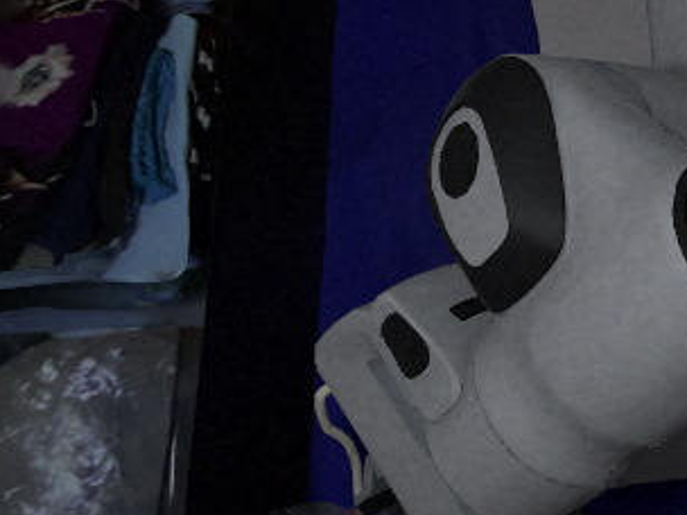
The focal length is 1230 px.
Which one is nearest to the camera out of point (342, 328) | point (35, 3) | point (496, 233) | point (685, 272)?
point (685, 272)

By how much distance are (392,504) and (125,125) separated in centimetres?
44.2

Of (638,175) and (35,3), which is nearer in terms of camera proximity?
(638,175)

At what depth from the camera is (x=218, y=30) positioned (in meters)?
1.15

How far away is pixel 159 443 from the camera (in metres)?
1.03

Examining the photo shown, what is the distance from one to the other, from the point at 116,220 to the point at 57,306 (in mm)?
205

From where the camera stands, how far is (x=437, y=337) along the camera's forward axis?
1.786 feet

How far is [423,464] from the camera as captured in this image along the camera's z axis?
1.941ft

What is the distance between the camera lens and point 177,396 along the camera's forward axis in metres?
1.04

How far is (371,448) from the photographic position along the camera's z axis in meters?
0.62

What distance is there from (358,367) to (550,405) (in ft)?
0.48

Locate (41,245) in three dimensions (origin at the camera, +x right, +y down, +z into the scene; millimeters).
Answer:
(-228, -9, 939)

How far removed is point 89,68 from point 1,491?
374mm

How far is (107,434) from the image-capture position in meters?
1.05

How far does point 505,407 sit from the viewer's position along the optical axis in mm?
504

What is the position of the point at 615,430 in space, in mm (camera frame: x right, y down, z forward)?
(106, 67, 472)

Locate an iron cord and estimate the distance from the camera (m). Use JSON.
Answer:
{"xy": [328, 428], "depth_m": 0.819}

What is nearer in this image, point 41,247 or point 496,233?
point 496,233
